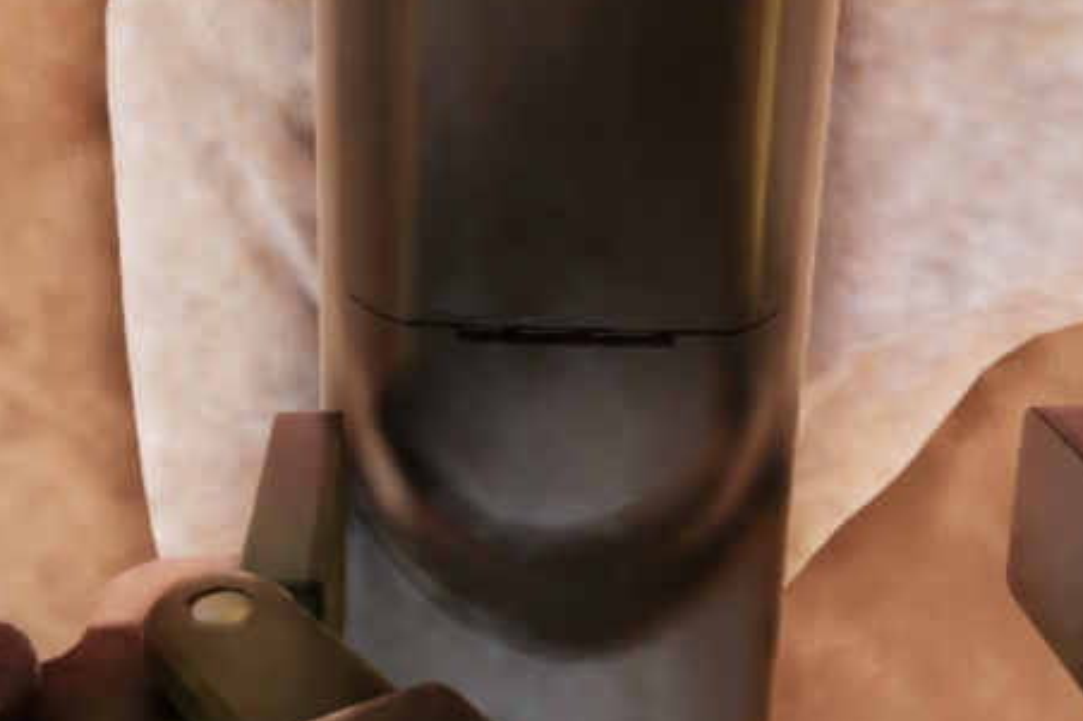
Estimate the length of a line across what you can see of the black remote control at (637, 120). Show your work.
Actual span ≈ 4.9 cm
Edges: (316, 91), (826, 138)
Span in the image = √((826 - 316)² + (138 - 91)²) = 512 px
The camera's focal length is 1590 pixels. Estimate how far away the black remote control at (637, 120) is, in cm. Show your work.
Distance = focal length · actual span / span in the image = 1590 · 4.9 / 512 = 15.2 cm
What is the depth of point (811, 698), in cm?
21.1
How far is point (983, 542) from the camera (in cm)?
21.0
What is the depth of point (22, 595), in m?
0.191
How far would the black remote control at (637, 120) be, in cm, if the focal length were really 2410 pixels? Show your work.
Distance = focal length · actual span / span in the image = 2410 · 4.9 / 512 = 23.1 cm
